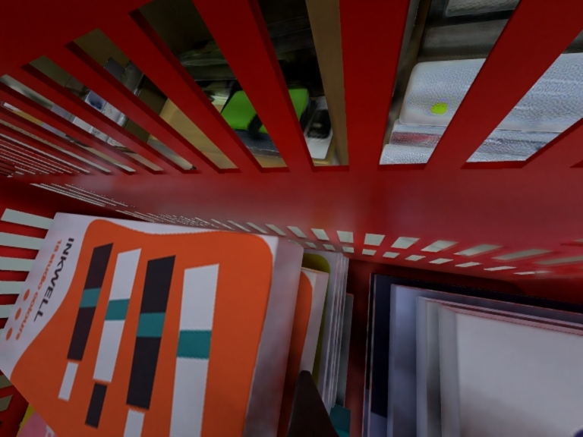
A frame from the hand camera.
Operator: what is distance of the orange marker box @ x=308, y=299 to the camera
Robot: approx. 10.2 centimetres
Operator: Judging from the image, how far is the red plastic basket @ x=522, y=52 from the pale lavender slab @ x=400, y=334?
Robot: approx. 13.4 centimetres
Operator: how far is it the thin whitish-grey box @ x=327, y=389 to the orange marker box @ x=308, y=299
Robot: approx. 8.5 centimetres
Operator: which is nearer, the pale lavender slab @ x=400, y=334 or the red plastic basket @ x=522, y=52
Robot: the red plastic basket
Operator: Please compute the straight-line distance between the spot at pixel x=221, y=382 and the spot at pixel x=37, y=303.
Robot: approx. 16.4 centimetres
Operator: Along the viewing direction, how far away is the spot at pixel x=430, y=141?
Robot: approx. 25.3 centimetres
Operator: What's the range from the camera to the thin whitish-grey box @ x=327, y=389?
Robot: approx. 13.4 centimetres
